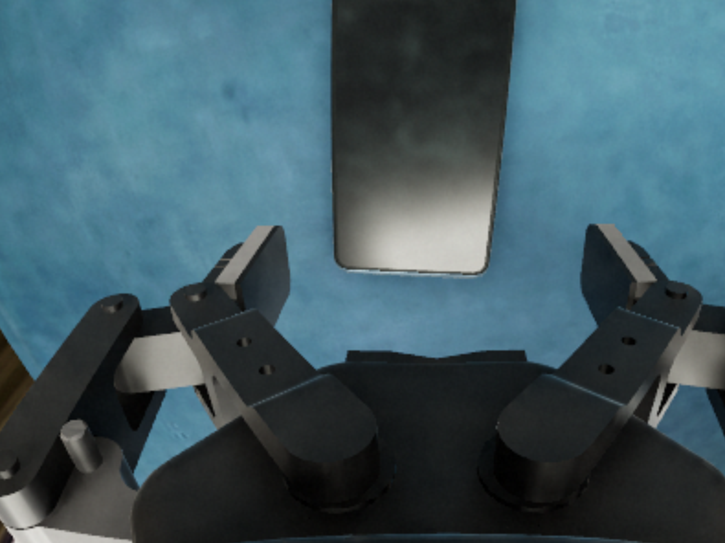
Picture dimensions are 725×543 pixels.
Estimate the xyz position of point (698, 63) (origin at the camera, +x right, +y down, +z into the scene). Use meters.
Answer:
(0.144, -0.089, 0.184)

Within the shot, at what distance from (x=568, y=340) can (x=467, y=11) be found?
6.90 inches

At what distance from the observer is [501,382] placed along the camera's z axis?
0.080 m

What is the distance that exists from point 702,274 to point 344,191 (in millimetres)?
189

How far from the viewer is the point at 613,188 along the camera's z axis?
21.9 centimetres

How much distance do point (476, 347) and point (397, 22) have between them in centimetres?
16.8

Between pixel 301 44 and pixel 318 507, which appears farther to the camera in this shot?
pixel 301 44

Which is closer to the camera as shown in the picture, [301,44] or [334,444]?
[334,444]

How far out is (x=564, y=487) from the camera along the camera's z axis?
5.6 cm

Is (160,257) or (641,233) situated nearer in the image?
(641,233)

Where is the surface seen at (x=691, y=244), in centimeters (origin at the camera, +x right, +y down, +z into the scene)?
(16.4, -1.1, 22.9)

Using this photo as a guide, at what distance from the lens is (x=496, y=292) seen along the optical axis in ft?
0.835

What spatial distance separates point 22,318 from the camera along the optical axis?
305 mm

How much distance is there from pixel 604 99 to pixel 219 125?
0.554 feet

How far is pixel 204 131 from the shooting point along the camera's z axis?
0.227 m

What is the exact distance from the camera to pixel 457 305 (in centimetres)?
26.1

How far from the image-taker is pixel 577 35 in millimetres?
187

